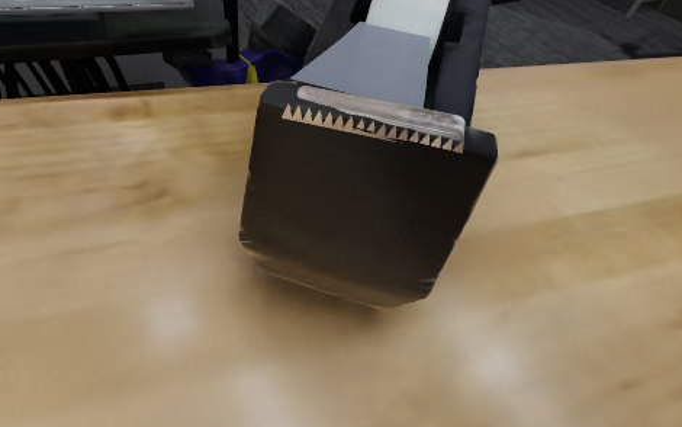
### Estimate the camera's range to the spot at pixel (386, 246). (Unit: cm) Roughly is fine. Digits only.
7

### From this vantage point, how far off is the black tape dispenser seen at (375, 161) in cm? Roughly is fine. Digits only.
6

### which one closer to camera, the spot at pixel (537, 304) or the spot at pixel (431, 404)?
spot at pixel (431, 404)

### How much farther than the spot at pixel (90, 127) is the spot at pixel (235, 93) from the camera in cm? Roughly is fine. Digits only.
3

